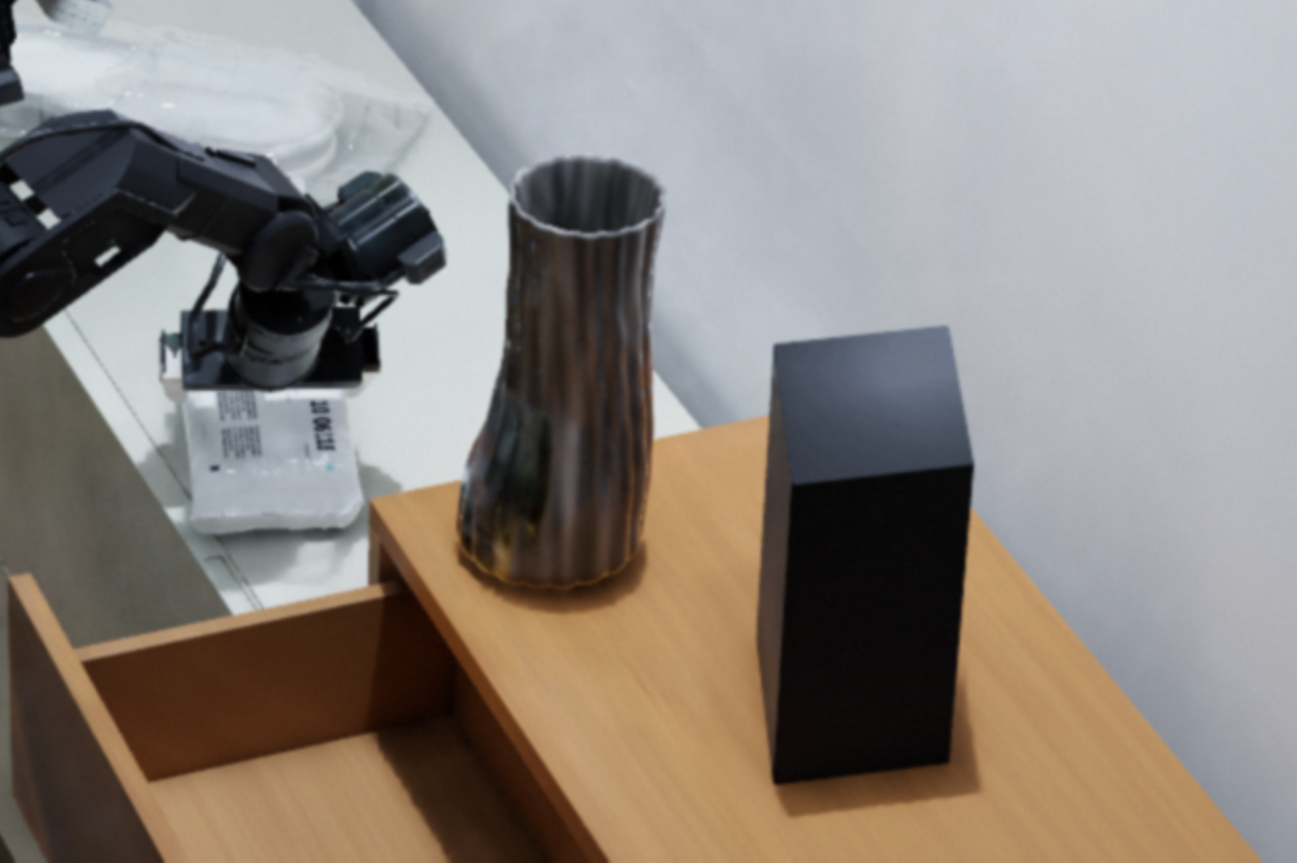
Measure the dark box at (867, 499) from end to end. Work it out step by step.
Actual size: about 23.2 cm
Opposite edges: (851, 775), (877, 333)
Apparent size = sqrt((877 - 851)^2 + (775 - 333)^2) = 443 px
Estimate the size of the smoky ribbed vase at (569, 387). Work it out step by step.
Actual size: about 24.1 cm
Opposite edges: (540, 586), (604, 157)
Apparent size = sqrt((604 - 540)^2 + (586 - 157)^2) = 434 px
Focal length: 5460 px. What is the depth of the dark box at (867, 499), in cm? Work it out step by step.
Distance = focal length * actual size / apparent size = 5460 * 23.2 / 443 = 285.9 cm
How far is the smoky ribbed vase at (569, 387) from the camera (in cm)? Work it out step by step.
Distance = focal length * actual size / apparent size = 5460 * 24.1 / 434 = 303.2 cm
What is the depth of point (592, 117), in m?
3.572
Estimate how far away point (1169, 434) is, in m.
2.904
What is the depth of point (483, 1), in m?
3.714
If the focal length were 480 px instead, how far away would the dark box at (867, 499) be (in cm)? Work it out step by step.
Distance = focal length * actual size / apparent size = 480 * 23.2 / 443 = 25.1 cm
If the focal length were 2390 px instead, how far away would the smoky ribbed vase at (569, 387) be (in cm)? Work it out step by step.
Distance = focal length * actual size / apparent size = 2390 * 24.1 / 434 = 132.7 cm
